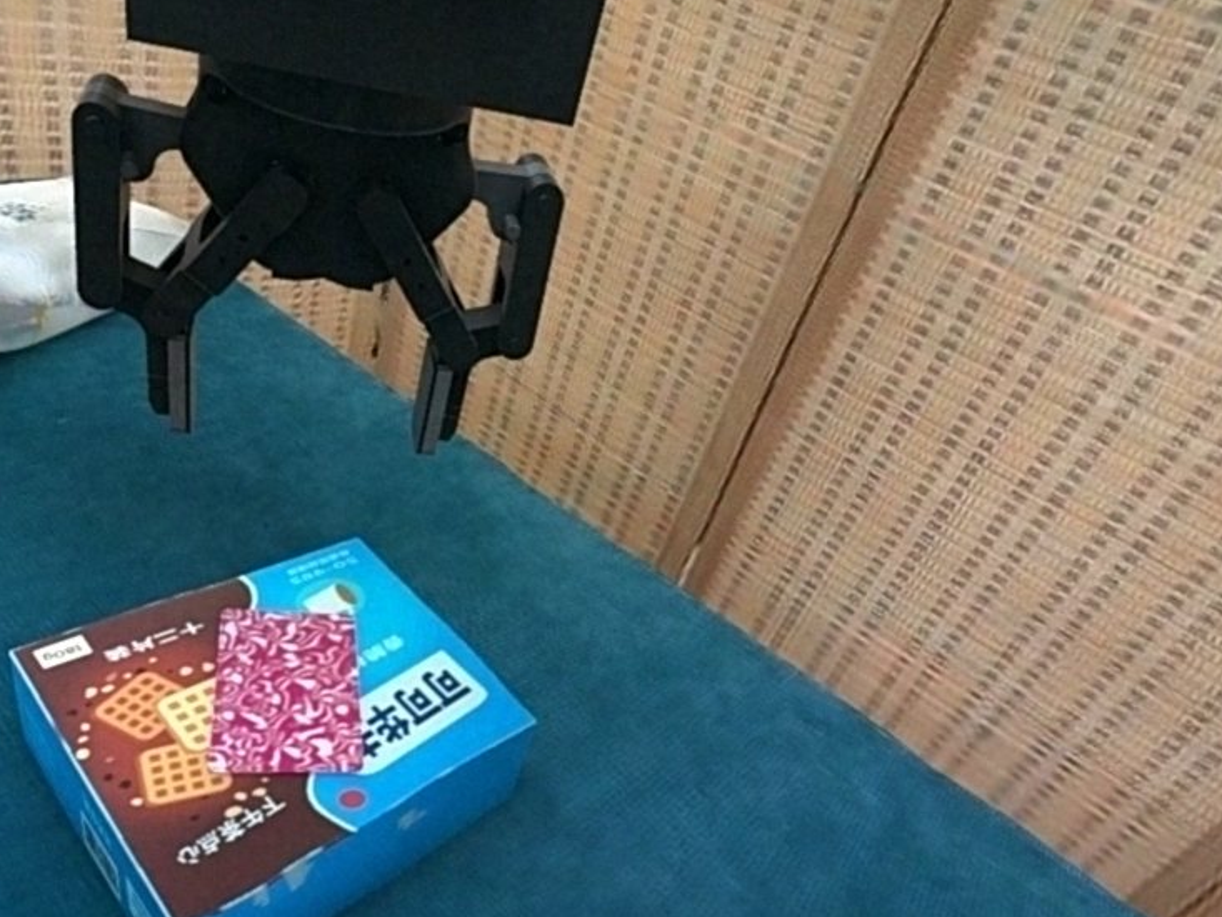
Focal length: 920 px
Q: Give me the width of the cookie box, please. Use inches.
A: 6.7 inches
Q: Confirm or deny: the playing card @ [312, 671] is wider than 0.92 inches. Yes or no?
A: yes
